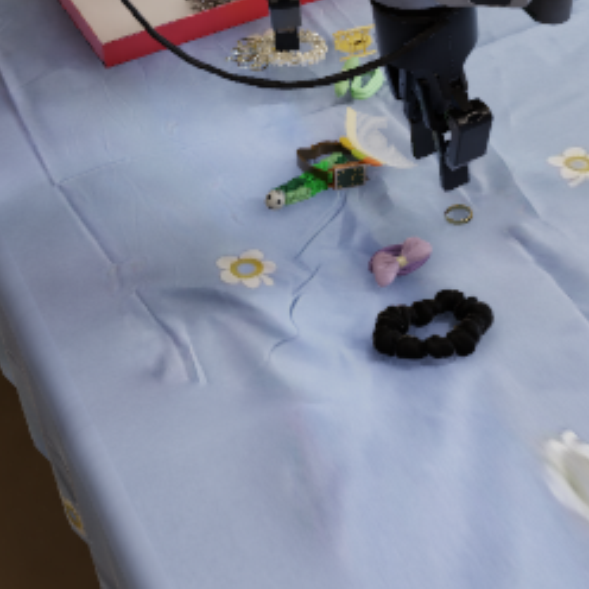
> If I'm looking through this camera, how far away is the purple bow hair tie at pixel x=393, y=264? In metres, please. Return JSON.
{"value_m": 1.34}
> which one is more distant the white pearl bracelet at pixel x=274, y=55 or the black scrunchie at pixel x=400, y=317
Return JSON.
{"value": "white pearl bracelet"}
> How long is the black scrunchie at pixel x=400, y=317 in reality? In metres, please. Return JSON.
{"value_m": 0.09}
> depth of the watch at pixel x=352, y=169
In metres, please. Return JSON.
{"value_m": 1.44}
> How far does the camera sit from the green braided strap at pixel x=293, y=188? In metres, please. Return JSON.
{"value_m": 1.45}
